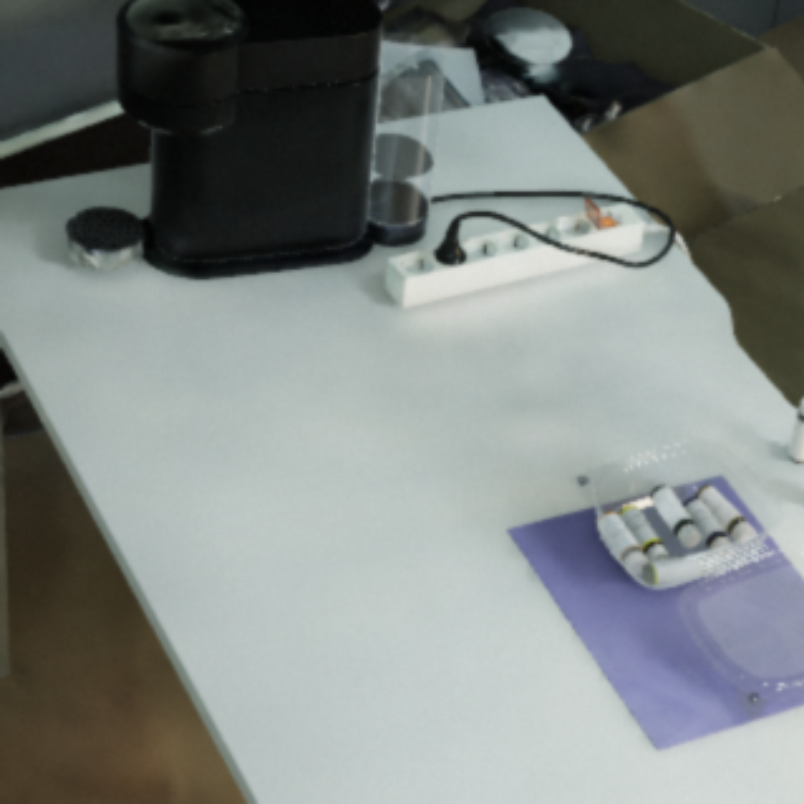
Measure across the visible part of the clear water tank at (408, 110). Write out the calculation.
True span ≈ 22.3 cm
Edges: (399, 226), (414, 35)
Span in pixels = √((414 − 399)² + (226 − 35)²) = 192 px
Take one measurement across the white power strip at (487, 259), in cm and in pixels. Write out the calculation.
True span ≈ 5.8 cm
Edges: (482, 237), (494, 284)
Span in pixels = √((494 − 482)² + (284 − 237)²) = 49 px
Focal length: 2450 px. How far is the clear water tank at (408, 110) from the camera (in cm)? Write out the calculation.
Depth = focal length × true span ÷ span in pixels = 2450 × 22.3 ÷ 192 = 284.6 cm
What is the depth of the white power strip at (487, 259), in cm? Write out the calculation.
Depth = focal length × true span ÷ span in pixels = 2450 × 5.8 ÷ 49 = 290.0 cm
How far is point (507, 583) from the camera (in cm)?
244.9
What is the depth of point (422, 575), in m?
2.441
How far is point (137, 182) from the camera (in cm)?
290.1
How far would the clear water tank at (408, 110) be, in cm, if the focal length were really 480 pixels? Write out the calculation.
Depth = focal length × true span ÷ span in pixels = 480 × 22.3 ÷ 192 = 55.8 cm
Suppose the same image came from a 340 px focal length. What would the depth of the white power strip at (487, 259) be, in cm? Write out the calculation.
Depth = focal length × true span ÷ span in pixels = 340 × 5.8 ÷ 49 = 40.2 cm
